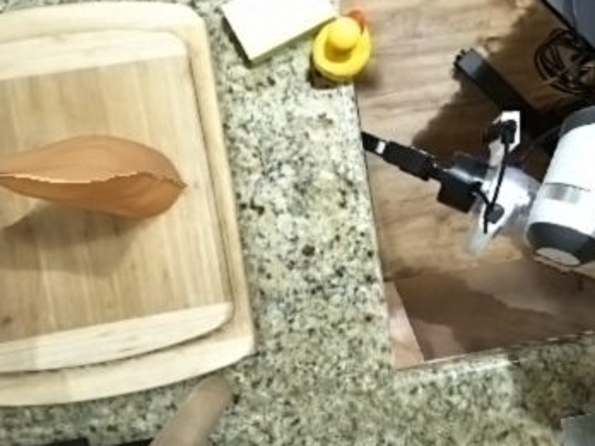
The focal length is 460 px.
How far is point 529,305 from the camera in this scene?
827 millimetres

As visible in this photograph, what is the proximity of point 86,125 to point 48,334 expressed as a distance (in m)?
0.23

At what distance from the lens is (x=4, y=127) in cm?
57.6

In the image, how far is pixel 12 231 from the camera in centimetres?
58.2

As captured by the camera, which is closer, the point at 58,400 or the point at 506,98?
the point at 58,400

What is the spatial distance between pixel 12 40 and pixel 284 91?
30.2cm

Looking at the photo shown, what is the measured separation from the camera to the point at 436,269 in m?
1.38

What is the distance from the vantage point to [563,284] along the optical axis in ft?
2.99

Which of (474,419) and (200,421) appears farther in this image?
(474,419)

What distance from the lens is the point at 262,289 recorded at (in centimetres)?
58.4

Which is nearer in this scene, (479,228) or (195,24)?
(479,228)

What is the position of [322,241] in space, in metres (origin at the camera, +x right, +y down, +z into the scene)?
(0.035, 0.022, 0.570)

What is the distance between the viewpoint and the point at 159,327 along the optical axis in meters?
0.57

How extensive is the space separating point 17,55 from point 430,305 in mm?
802

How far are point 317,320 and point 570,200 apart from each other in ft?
1.07

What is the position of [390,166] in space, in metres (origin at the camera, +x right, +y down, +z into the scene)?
(0.293, -0.175, 1.383)

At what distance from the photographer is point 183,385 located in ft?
1.98
